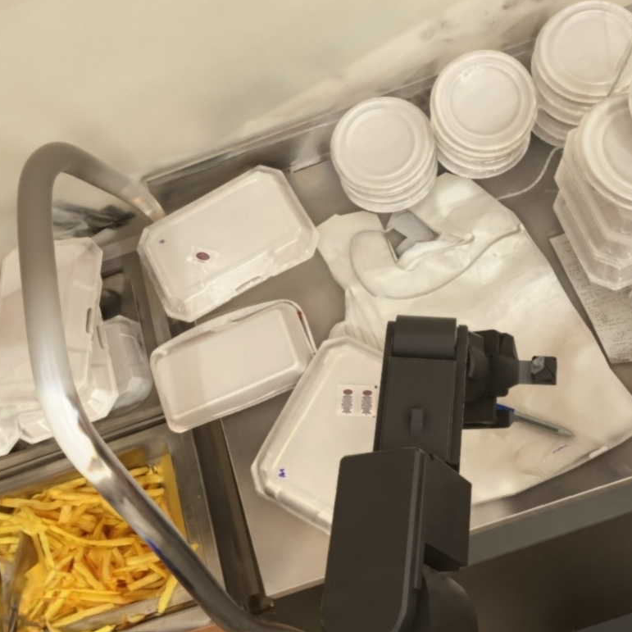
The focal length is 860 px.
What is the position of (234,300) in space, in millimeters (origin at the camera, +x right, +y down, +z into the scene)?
(-116, -22, 1238)

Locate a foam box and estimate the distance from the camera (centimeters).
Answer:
(256, 226), 116.9 centimeters

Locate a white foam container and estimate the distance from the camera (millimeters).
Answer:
(258, 355), 1113 millimeters

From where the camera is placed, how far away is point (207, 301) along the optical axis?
116.5 cm

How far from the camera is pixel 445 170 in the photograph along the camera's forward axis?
1247 millimetres

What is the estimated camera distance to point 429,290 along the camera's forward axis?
113.2 cm

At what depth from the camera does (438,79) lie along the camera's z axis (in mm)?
1118

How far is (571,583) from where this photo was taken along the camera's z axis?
174.9 centimetres

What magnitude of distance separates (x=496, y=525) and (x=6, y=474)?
0.67 metres

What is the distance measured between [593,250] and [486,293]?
0.15 meters

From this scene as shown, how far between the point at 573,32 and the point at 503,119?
133 millimetres

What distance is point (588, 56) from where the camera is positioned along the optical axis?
41.96 inches

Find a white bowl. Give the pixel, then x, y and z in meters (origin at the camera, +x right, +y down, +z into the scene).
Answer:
[495,118], at (0.231, -0.254, 1.109)

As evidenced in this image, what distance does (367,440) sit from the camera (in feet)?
3.41

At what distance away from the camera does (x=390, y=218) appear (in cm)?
121.8

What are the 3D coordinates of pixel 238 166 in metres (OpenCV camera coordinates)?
(-0.111, -0.216, 1.266)

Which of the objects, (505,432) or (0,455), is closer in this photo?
(505,432)

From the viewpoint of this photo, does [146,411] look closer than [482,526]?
No

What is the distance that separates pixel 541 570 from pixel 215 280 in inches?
40.86

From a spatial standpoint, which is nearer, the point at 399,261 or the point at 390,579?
the point at 390,579
